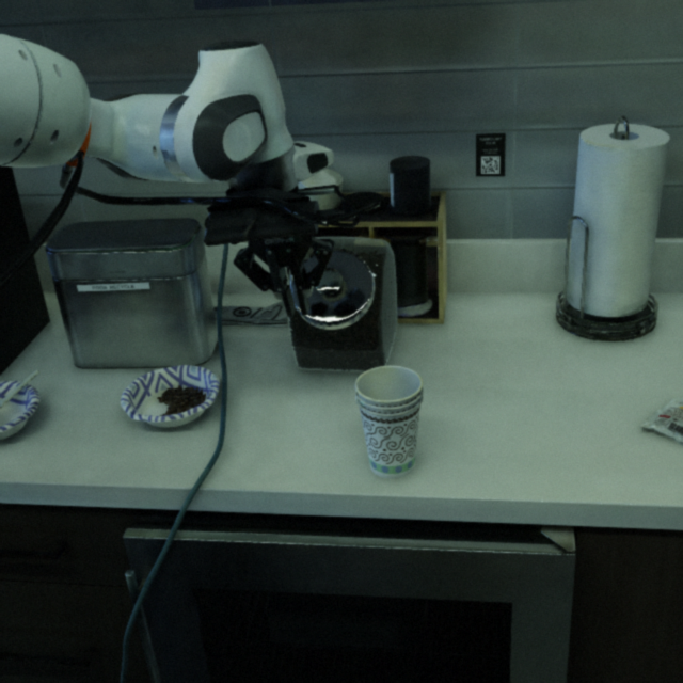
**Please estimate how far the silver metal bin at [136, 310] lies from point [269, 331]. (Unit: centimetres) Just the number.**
25

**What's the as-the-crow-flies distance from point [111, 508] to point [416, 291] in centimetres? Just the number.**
64

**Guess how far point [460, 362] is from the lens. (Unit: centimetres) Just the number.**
148

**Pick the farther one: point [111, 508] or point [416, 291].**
point [416, 291]

